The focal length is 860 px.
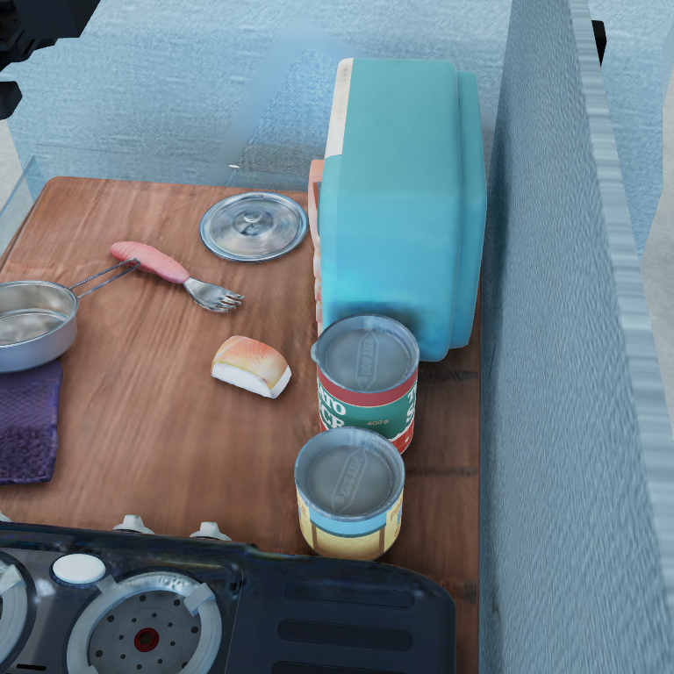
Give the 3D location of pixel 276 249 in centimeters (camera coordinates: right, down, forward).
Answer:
(-5.2, -7.5, 74.0)

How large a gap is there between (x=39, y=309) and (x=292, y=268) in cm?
20.8

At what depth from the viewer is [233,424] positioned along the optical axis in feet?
2.02

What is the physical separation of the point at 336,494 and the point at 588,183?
274 mm

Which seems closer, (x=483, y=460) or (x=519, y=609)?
(x=519, y=609)

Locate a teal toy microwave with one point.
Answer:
(412, 242)

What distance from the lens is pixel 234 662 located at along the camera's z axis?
1.497 ft

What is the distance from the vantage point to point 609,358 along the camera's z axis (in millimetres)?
260

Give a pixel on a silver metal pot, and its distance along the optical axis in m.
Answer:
(26, 307), 0.693 m

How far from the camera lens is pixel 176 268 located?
2.323ft

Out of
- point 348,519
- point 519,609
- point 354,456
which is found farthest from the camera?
point 354,456

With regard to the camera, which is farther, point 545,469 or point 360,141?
point 360,141

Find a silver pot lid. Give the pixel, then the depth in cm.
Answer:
(251, 236), 74.6 cm

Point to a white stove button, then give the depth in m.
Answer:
[72, 567], 0.494 m

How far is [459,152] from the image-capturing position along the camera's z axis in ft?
1.90

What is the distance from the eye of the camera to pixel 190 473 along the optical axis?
0.59 m

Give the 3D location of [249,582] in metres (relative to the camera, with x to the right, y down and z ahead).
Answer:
(-0.049, 0.139, 0.487)

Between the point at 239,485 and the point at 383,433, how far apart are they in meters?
0.10

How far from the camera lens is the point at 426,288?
0.57 m

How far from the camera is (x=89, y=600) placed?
48.2 cm

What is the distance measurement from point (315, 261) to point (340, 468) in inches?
5.63
